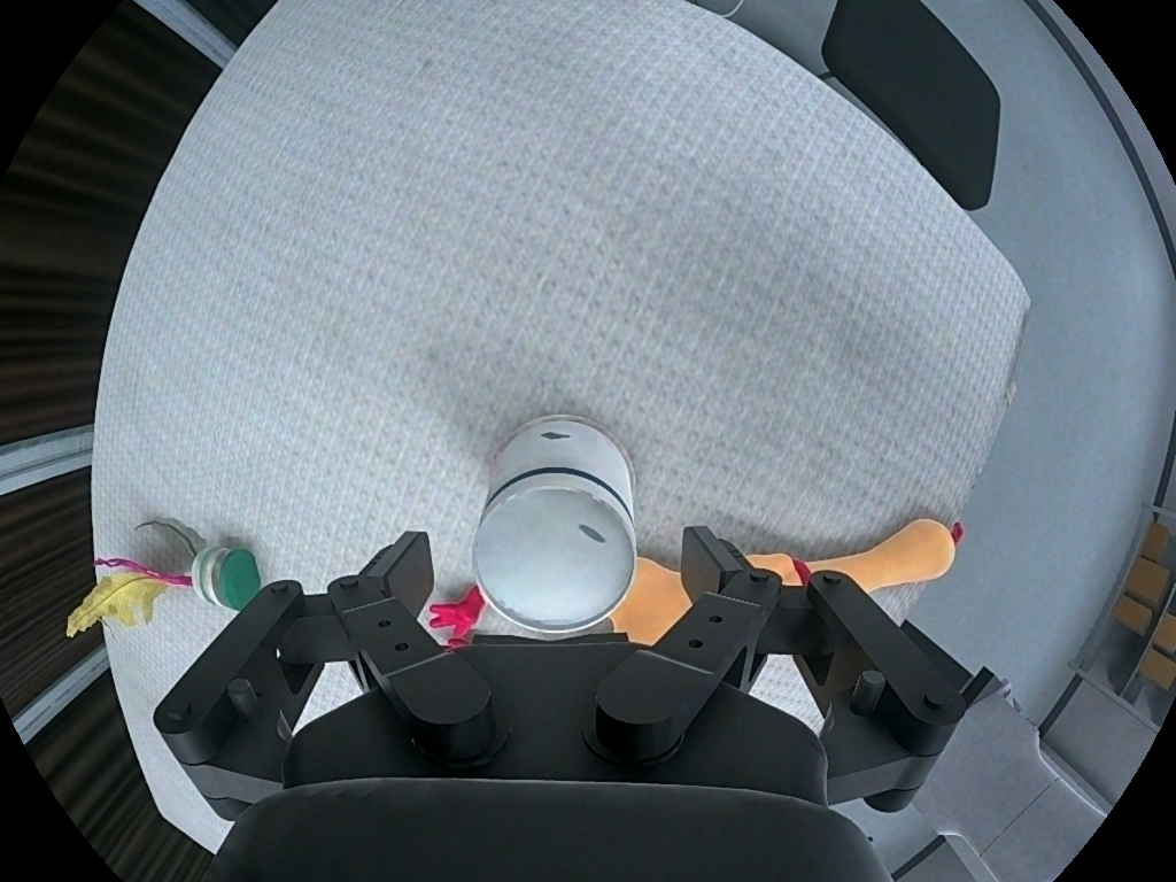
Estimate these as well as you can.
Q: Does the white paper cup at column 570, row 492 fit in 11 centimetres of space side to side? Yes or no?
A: Yes
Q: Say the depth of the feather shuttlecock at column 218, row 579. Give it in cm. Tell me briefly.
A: Somewhere near 18.8 centimetres.
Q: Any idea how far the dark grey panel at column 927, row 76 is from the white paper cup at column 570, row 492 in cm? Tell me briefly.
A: Approximately 88.1 centimetres.
